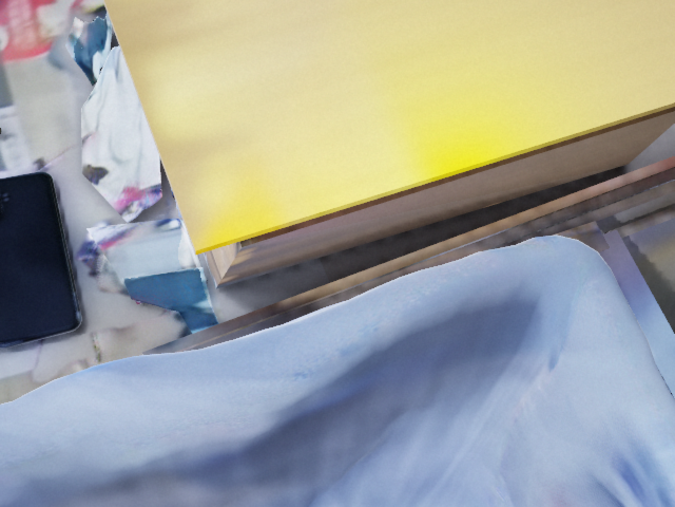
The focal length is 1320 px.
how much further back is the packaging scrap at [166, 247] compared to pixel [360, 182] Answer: 6 inches
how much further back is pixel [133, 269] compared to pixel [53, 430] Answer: 8 inches
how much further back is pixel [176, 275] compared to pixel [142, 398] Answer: 8 inches
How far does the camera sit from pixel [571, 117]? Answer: 42 inches
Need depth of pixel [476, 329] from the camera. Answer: 41 inches
